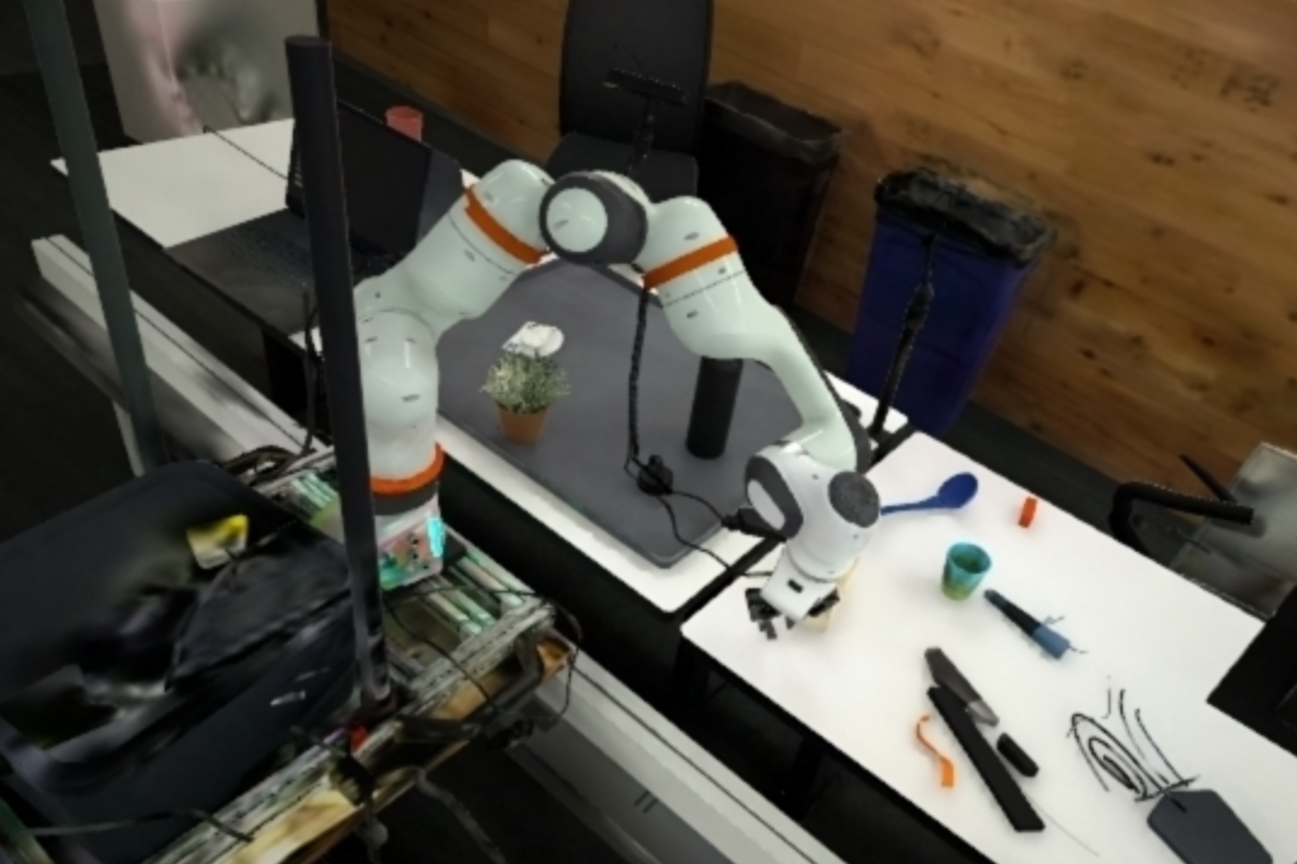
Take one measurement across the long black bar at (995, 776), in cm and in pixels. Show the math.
True span ~ 24.1 cm
Edge pixels: (932, 684), (1033, 832)
Span in the image = sqrt((1033 - 932)**2 + (832 - 684)**2) = 179 px
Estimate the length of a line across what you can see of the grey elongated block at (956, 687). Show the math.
True span ~ 14.3 cm
Edge pixels: (925, 651), (989, 725)
Span in the image = sqrt((989 - 925)**2 + (725 - 651)**2) = 98 px
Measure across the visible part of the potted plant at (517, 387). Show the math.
True span ~ 10.6 cm
Edge pixels: (496, 372), (549, 410)
Span in the image = sqrt((549 - 496)**2 + (410 - 372)**2) = 65 px
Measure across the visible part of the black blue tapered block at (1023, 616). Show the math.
True span ~ 14.9 cm
Edge pixels: (991, 590), (1064, 651)
Span in the image = sqrt((1064 - 991)**2 + (651 - 590)**2) = 95 px
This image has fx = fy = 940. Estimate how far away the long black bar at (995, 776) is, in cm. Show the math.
Distance = focal length * true span / span in the image = 940 * 24.1 / 179 = 126.6 cm
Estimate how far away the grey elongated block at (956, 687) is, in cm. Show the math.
Distance = focal length * true span / span in the image = 940 * 14.3 / 98 = 137.2 cm
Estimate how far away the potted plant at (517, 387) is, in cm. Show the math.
Distance = focal length * true span / span in the image = 940 * 10.6 / 65 = 153.3 cm
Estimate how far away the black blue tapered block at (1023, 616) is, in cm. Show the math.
Distance = focal length * true span / span in the image = 940 * 14.9 / 95 = 147.4 cm
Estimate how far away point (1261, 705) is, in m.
1.10
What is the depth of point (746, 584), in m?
1.49
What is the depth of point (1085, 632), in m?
1.55
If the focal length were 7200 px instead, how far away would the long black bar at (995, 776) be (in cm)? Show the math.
Distance = focal length * true span / span in the image = 7200 * 24.1 / 179 = 969.4 cm
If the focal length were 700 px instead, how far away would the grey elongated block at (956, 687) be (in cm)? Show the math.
Distance = focal length * true span / span in the image = 700 * 14.3 / 98 = 102.1 cm
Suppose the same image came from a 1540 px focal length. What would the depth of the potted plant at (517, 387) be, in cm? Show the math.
Distance = focal length * true span / span in the image = 1540 * 10.6 / 65 = 251.1 cm
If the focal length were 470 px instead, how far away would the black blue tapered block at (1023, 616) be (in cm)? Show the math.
Distance = focal length * true span / span in the image = 470 * 14.9 / 95 = 73.7 cm
